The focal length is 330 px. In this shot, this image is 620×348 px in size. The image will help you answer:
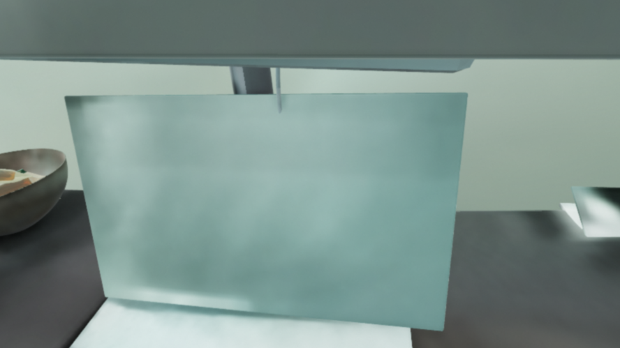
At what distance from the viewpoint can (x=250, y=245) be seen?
366 mm

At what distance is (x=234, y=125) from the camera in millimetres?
336

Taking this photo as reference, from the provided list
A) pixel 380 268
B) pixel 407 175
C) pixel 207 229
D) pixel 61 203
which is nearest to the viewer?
pixel 407 175

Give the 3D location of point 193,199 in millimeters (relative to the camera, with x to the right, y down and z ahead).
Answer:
(-126, 28, 366)

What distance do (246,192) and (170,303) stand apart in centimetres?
18.7

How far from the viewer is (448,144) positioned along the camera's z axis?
0.301m

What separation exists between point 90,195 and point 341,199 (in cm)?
28.8

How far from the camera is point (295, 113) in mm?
321

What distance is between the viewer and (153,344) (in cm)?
36.9

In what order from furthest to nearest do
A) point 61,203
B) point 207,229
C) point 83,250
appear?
point 61,203, point 83,250, point 207,229

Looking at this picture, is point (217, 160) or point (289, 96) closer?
point (289, 96)

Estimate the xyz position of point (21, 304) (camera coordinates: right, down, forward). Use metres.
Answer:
(-0.498, 0.226, 0.589)

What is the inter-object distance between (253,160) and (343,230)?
0.116m

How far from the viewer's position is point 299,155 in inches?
13.03

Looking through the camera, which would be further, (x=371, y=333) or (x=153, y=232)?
(x=153, y=232)

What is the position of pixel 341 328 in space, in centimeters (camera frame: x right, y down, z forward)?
(3.4, 17.0, 36.3)

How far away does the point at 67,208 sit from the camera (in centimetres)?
86.7

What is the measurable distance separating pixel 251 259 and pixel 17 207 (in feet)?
2.012

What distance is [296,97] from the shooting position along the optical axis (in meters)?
0.318

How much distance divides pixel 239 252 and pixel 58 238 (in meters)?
0.615

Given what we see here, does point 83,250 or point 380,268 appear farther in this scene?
point 83,250

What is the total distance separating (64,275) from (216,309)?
43.5 cm

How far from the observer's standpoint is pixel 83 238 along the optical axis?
0.747 meters
